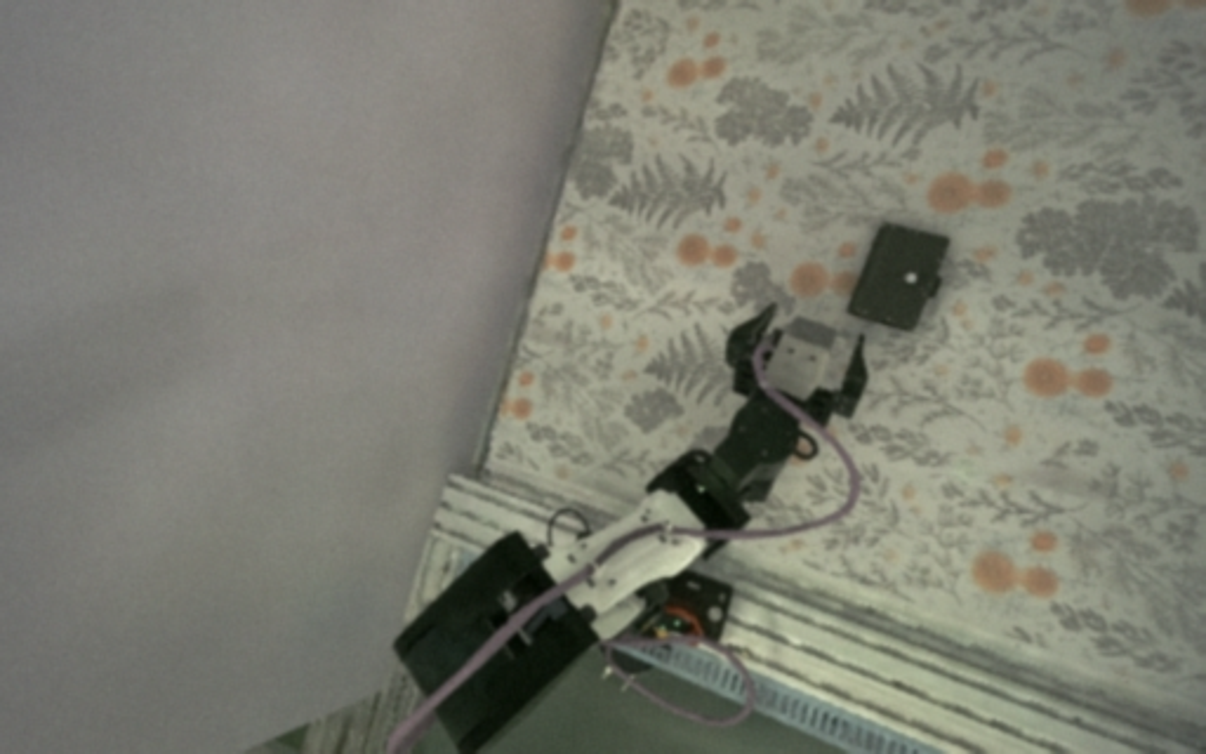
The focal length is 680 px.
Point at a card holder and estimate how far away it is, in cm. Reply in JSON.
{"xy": [896, 262], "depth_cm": 74.1}
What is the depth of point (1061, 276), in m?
0.70
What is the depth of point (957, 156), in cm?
75.1
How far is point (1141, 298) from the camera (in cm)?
67.2
